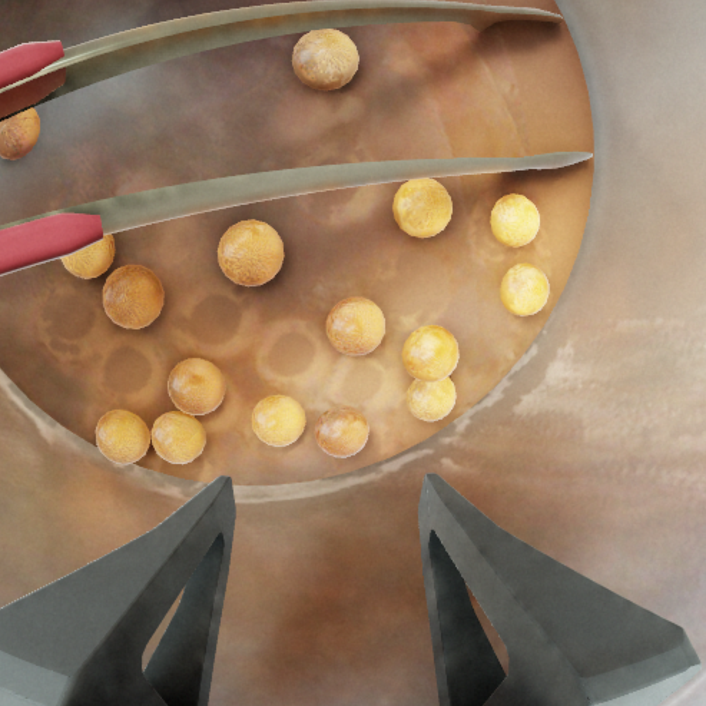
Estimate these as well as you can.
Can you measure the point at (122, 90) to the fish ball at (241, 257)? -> I get 8.9 centimeters.
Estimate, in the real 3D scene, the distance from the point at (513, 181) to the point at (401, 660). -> That's roughly 20.3 centimeters.
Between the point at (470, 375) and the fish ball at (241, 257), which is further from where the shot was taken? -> The point at (470, 375).
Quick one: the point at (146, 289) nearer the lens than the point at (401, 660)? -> no
